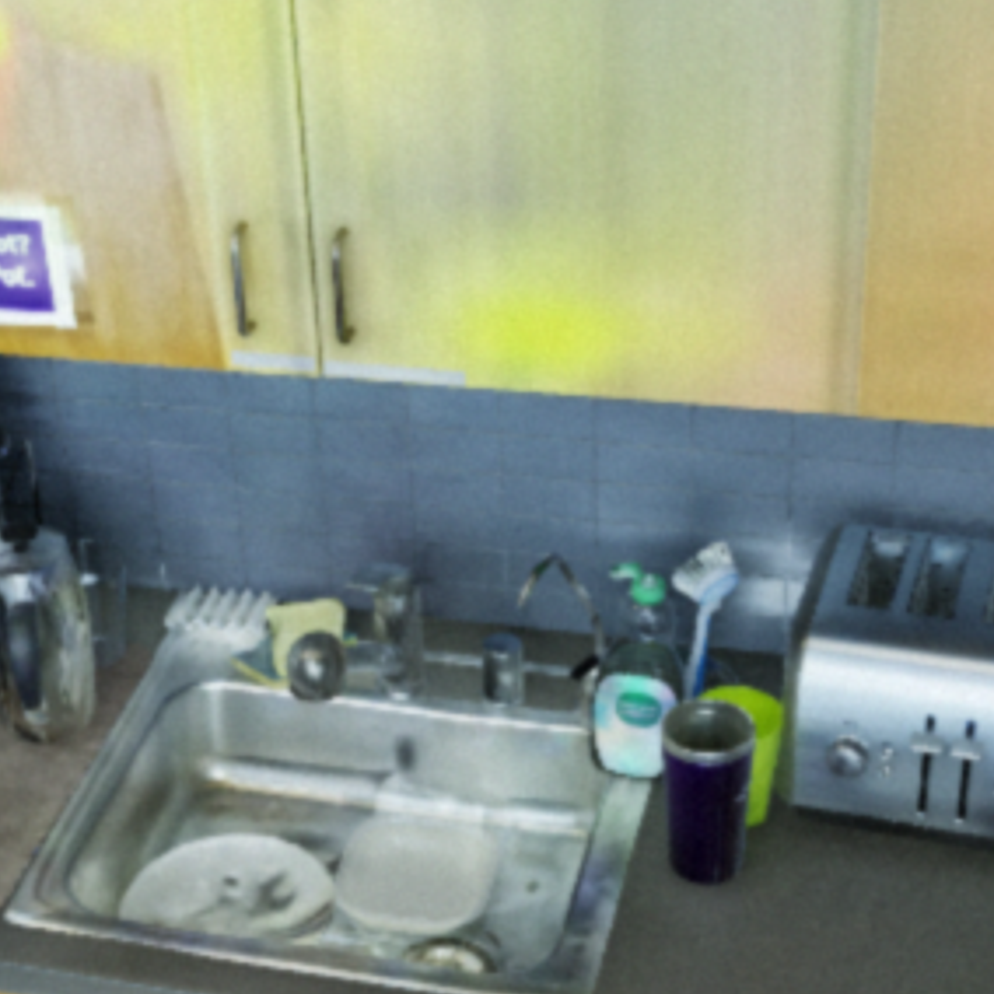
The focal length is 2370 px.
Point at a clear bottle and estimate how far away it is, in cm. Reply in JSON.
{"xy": [631, 750], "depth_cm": 227.1}
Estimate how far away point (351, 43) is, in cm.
190.4
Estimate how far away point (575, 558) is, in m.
2.475
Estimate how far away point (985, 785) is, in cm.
210.8
